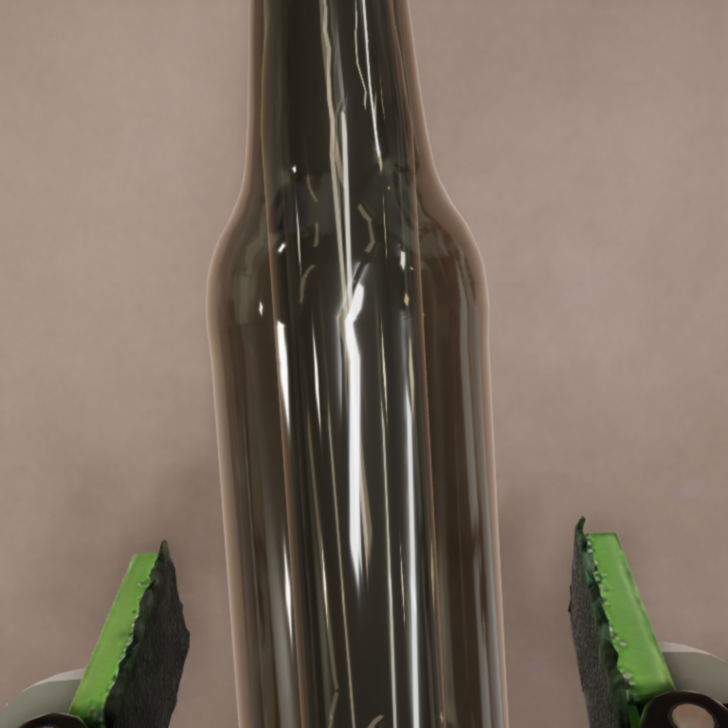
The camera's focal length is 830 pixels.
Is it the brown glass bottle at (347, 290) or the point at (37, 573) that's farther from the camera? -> Measured from the camera, the farther of the brown glass bottle at (347, 290) and the point at (37, 573) is the point at (37, 573).
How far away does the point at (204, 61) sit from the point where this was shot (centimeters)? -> Looking through the camera, the point at (204, 61) is about 17.9 cm away.
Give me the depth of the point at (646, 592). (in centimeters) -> Looking through the camera, the point at (646, 592) is about 18.4 cm away.
